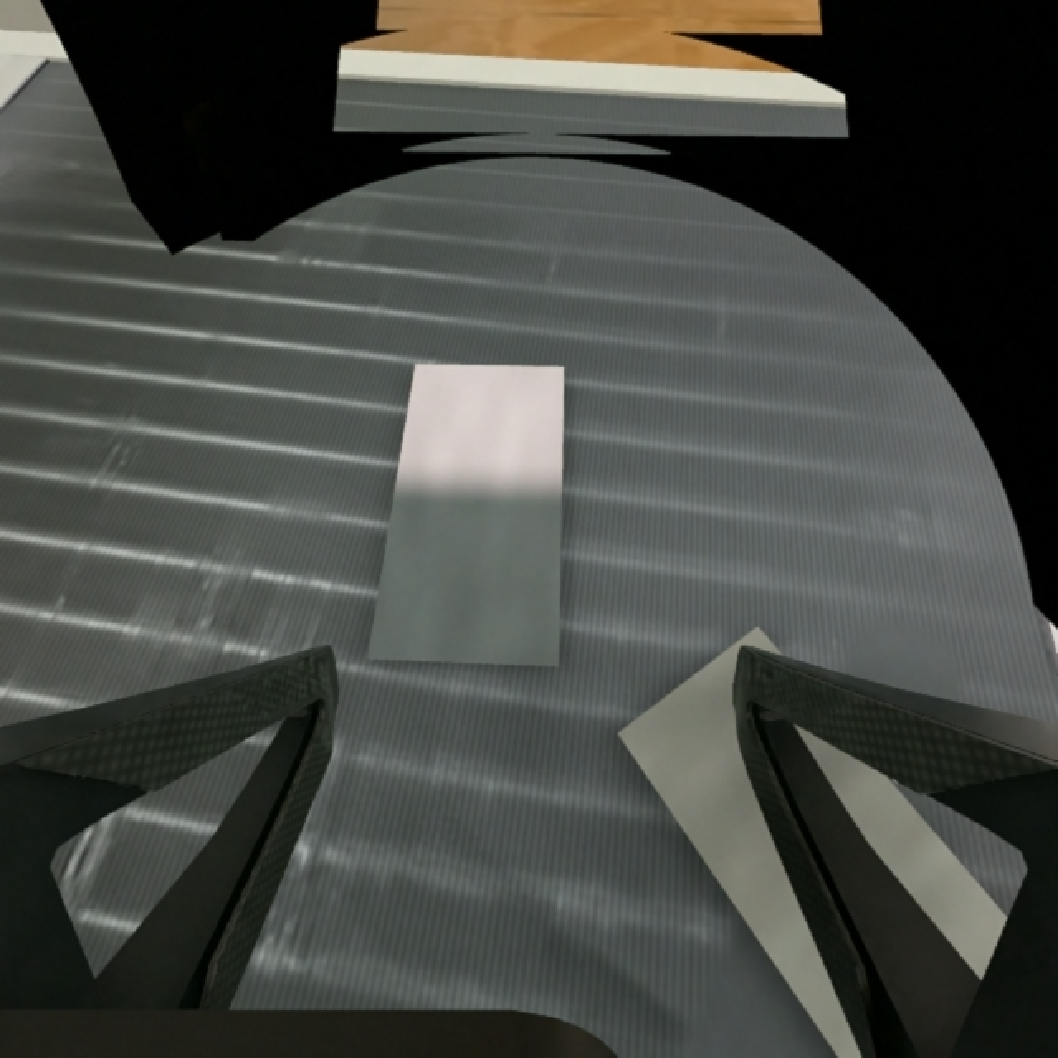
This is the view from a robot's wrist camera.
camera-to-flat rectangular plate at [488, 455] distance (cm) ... 15.6
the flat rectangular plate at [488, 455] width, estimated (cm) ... 5.4
